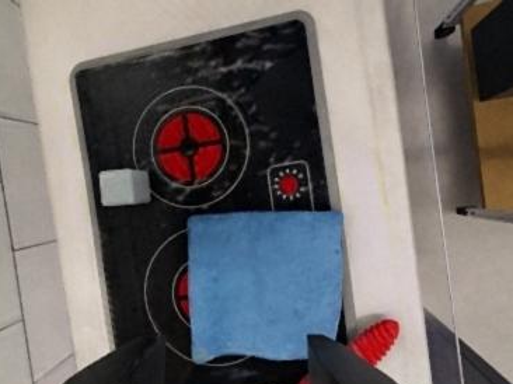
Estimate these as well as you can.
Input: After going 20 cm forward, am I still short of the blue cloth at x=264, y=293?
Output: no
Input: tool tip to the block at x=131, y=187, distance please
Answer in cm.
Output: 13.3
Input: Relative to the gripper's current aim, how far over and up or down is the blue cloth at x=264, y=293 in cm? Positive means left and up.
Output: (-1.3, +1.0)
Input: Looking at the image, does pixel x=77, y=115 sit to the right of the end effector?
Output: no
Input: Before grasping pixel x=237, y=143, what lateral and vertical alignment move is needed in cm? Positive means left and up.
Output: (+0.6, +11.8)
Input: Give the along-axis distance from the fingertip plane to pixel x=237, y=143. Answer in cm.
Output: 7.6
Input: For the fingers to point straight at pixel x=272, y=206, how much horizontal and vertical travel is needed in cm? Count left and up as positive.
Output: (-1.9, +7.2)
Input: 20 cm forward along the gripper axis — would that still leave it short of pixel x=77, y=115?
Output: no
